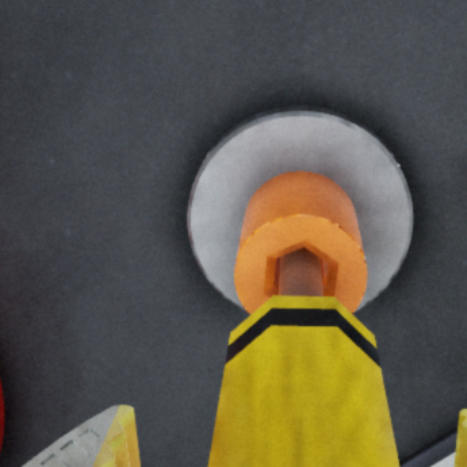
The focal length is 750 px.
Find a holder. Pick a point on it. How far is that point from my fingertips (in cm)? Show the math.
Where the fingertips would meet: pixel (297, 452), depth ≈ 10.9 cm
Holder: pixel (247, 187), depth ≈ 18.2 cm
Forward = object depth − fingertip depth = 18.2 − 10.9 = 7.3 cm
Right of the fingertips ≈ -1.2 cm
Down from the fingertips ≈ -5.0 cm
Straight-line distance = √(forward² + right² + down²) = √(7.3² + (-1.2)² + (-5.0)²) = 8.9 cm
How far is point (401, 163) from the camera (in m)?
0.189
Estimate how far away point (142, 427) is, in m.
0.224
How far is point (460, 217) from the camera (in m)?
0.195
